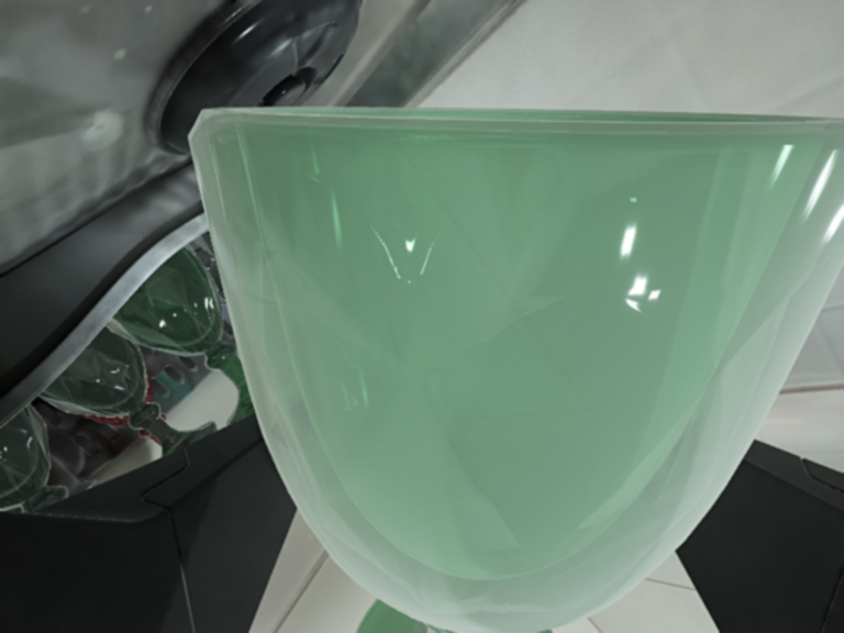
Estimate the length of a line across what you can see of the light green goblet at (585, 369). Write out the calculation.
Real size ≈ 5.6 cm
Edges: (243, 369), (790, 369)
Size in pixels = 790 - 243 = 547 px
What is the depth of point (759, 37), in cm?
23.7
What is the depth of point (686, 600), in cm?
64.4
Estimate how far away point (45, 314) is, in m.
0.250
